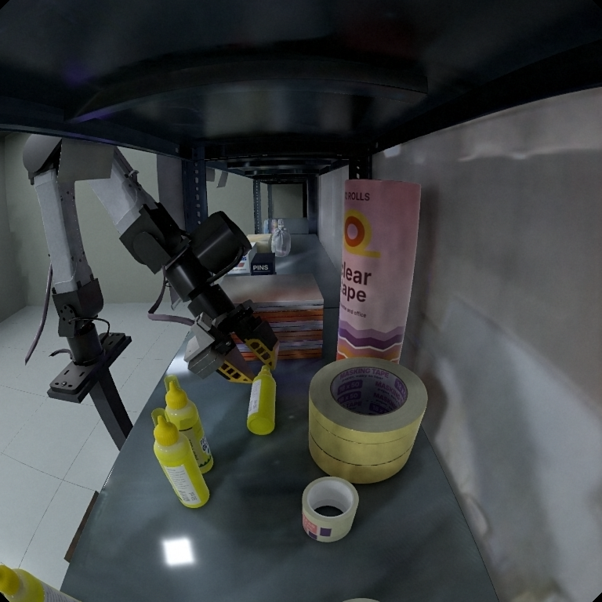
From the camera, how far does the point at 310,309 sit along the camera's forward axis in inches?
18.04

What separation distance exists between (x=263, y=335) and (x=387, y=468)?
0.732ft

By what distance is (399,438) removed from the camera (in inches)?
8.97

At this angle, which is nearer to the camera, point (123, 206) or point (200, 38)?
point (200, 38)

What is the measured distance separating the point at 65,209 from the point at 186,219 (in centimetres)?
26.8

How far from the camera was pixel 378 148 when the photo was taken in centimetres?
47.3

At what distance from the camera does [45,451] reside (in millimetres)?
1016

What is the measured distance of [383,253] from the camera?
0.306 meters

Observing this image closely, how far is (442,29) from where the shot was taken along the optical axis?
0.102 meters

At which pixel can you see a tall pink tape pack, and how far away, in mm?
[375, 222], 296 mm

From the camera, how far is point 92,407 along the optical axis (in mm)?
1436

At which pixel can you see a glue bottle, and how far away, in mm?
(183,478), 201 mm

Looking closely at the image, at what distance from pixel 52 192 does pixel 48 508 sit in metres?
1.454

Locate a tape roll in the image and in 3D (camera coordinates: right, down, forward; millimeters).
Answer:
(321, 458), at (21, 162, 266)

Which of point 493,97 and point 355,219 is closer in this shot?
point 493,97

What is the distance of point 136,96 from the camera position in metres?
0.165

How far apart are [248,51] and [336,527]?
0.366 metres

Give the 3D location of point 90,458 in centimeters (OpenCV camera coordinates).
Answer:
(-110.7, 82.6, 107.5)

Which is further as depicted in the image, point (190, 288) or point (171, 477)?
point (190, 288)

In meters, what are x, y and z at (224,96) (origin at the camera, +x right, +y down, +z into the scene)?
(-0.080, -0.214, 0.243)
